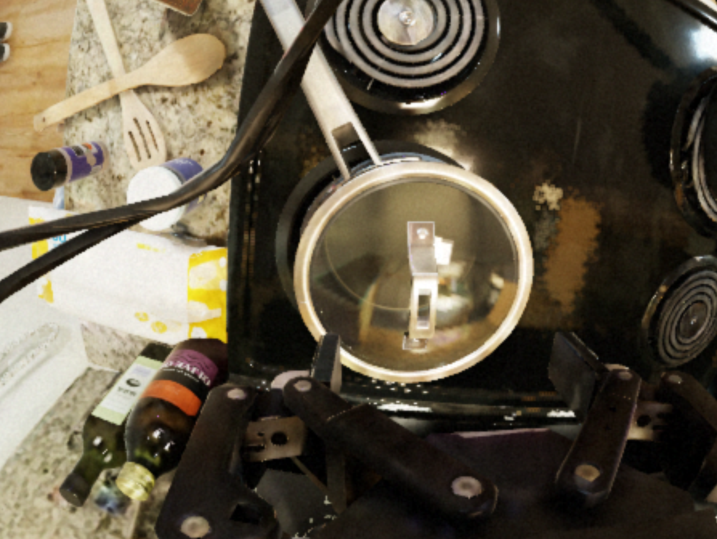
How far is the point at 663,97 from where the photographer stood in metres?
0.334

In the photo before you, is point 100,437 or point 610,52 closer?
point 610,52

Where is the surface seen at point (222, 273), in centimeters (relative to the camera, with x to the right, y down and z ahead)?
(-15.7, 0.5, 44.7)

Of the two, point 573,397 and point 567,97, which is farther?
point 567,97

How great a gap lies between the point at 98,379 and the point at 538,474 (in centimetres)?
65.3

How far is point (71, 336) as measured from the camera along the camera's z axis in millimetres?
627

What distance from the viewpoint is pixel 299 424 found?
0.105m

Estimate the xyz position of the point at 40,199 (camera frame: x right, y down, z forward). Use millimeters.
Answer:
(-1350, -283, 1324)

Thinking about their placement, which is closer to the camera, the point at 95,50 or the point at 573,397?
the point at 573,397

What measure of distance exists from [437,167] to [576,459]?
8.52 inches

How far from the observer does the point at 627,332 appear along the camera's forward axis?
0.446 m

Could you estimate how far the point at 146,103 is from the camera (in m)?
0.411

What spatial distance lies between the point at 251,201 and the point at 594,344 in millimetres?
448

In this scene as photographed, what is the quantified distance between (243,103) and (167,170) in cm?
10.2

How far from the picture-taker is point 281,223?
40.3cm

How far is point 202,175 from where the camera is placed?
10.0 cm

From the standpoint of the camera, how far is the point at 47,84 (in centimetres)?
114.6

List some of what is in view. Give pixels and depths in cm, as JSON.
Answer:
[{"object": "wooden spoon", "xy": [210, 50], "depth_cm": 38.1}, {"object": "glass lid", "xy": [448, 303], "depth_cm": 28.3}, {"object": "stove burner coil", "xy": [409, 26], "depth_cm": 31.9}]
